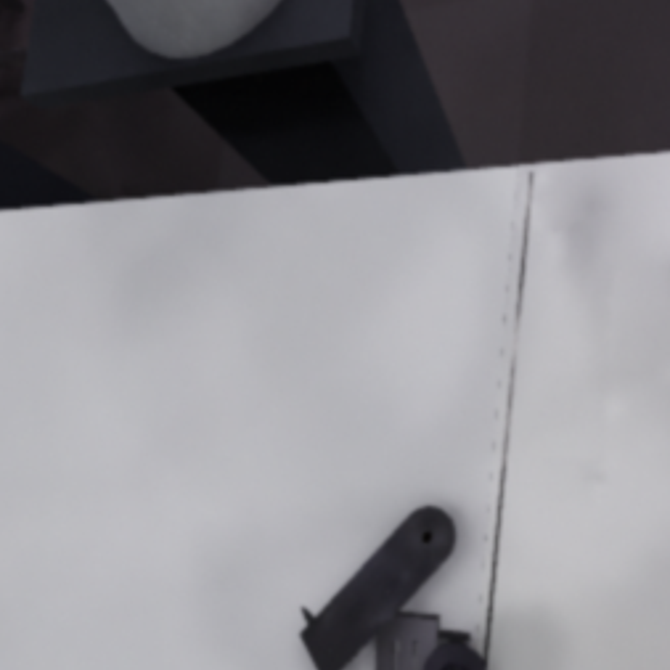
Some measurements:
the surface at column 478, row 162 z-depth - 111.6 cm.
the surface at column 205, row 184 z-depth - 145.2 cm.
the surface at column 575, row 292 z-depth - 23.7 cm.
